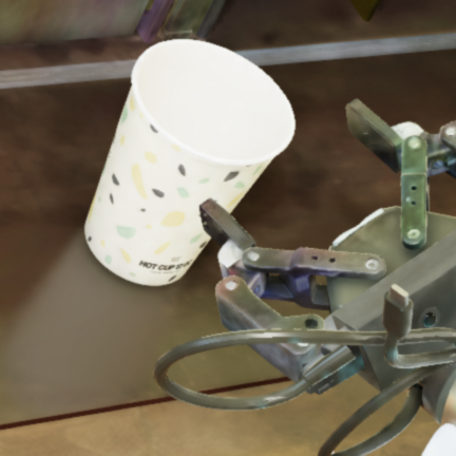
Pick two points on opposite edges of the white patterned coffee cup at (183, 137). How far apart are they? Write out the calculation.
True size ~ 13.0 cm
Endpoints: (92, 252), (246, 59)
Size in pixels = sqrt((246 - 92)**2 + (252 - 59)**2) = 247 px
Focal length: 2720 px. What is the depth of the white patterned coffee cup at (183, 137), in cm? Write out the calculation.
Depth = focal length * true size / size in pixels = 2720 * 13.0 / 247 = 143.2 cm
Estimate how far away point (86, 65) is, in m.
1.533
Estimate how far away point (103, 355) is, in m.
1.392
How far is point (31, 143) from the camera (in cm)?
148.1
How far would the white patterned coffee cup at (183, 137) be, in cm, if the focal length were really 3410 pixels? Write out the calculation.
Depth = focal length * true size / size in pixels = 3410 * 13.0 / 247 = 179.5 cm
